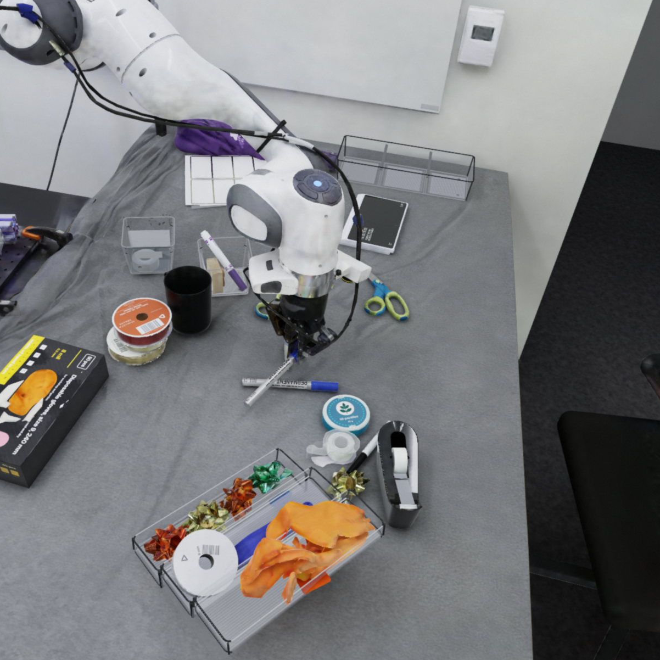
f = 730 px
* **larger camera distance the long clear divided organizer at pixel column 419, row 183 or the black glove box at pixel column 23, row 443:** long clear divided organizer
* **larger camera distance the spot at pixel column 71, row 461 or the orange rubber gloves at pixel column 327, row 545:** spot at pixel column 71, row 461
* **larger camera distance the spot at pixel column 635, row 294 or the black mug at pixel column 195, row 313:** spot at pixel column 635, row 294
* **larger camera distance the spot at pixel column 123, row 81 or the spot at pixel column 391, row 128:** spot at pixel column 391, row 128
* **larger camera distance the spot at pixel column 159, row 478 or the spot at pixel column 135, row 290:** spot at pixel column 135, row 290
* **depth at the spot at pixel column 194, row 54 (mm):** 1042
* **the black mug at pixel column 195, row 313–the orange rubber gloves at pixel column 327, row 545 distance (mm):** 553
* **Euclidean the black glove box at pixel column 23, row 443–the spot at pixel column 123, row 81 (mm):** 540
